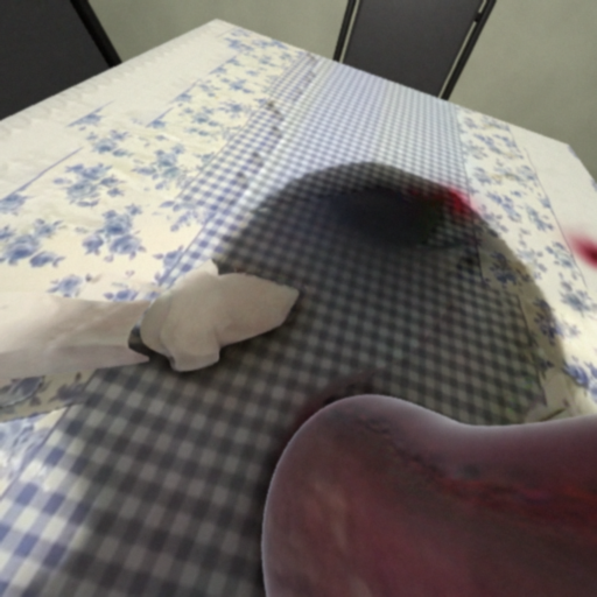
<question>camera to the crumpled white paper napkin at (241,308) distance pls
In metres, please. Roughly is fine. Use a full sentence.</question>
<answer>The crumpled white paper napkin at (241,308) sits 0.17 meters from the camera.</answer>
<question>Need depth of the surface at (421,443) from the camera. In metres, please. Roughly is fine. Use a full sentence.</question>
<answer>The photo places the surface at (421,443) at a depth of 0.09 meters.</answer>
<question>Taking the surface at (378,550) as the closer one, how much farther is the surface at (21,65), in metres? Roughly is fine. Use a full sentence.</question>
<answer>From the viewpoint, the surface at (21,65) is farther than the surface at (378,550) by approximately 0.26 meters.</answer>
